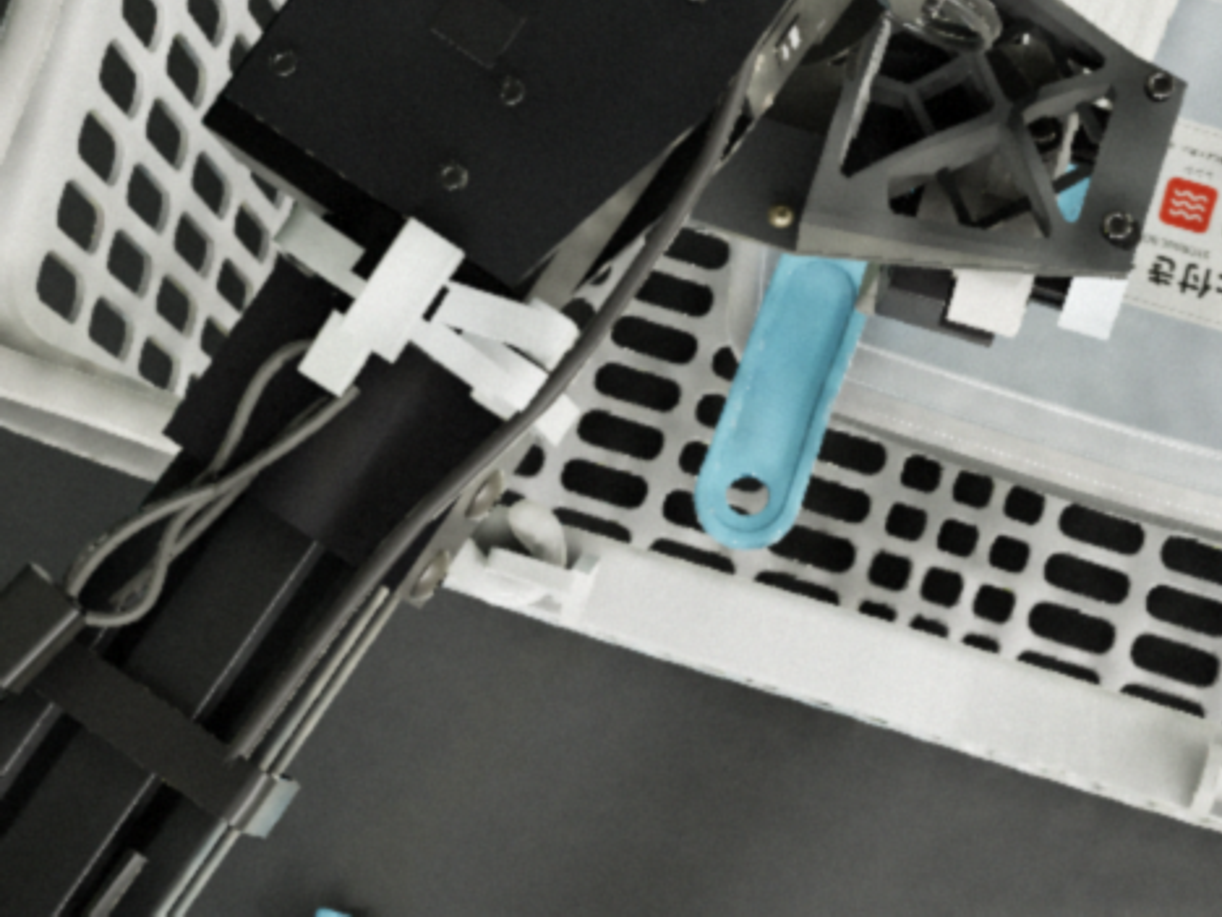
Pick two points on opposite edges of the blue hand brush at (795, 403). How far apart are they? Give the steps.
Real size: about 2.6 cm
Opposite edges: (733, 382), (829, 416)
Size in pixels = sqrt((829 - 733)^2 + (416 - 382)^2) = 102 px
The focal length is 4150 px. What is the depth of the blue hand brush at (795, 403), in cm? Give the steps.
Depth = focal length * real size / size in pixels = 4150 * 2.6 / 102 = 105.8 cm
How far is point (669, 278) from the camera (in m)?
1.155
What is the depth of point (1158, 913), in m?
1.113
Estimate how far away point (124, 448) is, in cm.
88.3
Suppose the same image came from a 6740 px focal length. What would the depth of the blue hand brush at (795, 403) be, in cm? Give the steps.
Depth = focal length * real size / size in pixels = 6740 * 2.6 / 102 = 171.8 cm
